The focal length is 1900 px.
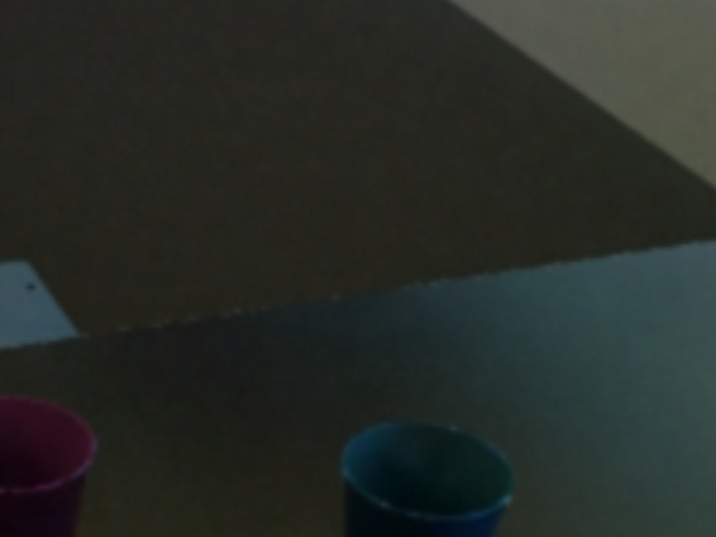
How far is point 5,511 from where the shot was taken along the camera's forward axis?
0.791 meters

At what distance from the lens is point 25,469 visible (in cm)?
86.3

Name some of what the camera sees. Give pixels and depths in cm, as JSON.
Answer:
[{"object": "blue plastic cup", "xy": [404, 500], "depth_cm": 88.6}, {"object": "purple plastic cup", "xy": [25, 531], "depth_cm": 80.1}]

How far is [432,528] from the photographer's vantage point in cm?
81.0

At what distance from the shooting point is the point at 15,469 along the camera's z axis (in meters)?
0.864

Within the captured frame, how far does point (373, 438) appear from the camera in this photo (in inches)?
34.11

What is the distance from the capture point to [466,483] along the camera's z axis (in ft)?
2.871

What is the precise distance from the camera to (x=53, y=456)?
2.809 feet

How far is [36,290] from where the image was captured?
198.3 centimetres
